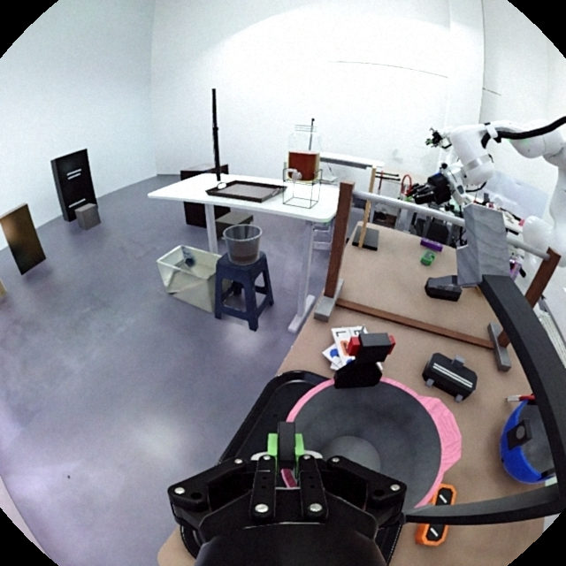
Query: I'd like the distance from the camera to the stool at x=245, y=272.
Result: 146.1 centimetres
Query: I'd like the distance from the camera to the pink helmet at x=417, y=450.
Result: 19.2 centimetres
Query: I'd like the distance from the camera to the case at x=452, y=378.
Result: 35.6 centimetres
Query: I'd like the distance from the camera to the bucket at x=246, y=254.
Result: 143.6 centimetres
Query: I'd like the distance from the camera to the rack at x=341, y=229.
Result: 45.6 centimetres
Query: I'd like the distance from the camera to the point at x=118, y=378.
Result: 124.1 centimetres
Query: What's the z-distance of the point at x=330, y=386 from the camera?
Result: 23.1 centimetres
